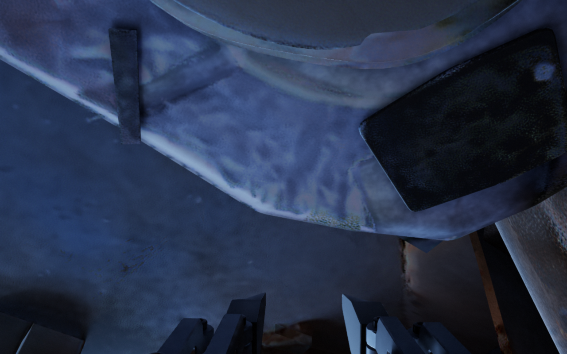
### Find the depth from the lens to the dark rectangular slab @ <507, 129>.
Approximately 37.5 cm.

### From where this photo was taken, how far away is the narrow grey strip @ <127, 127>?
The depth is 38.2 cm.

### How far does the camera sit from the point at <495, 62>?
Close to 34.2 cm.

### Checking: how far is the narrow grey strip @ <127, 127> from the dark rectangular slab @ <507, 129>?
Roughly 30.2 cm.

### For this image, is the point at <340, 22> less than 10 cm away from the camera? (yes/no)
no

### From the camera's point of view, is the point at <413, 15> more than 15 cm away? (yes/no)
yes

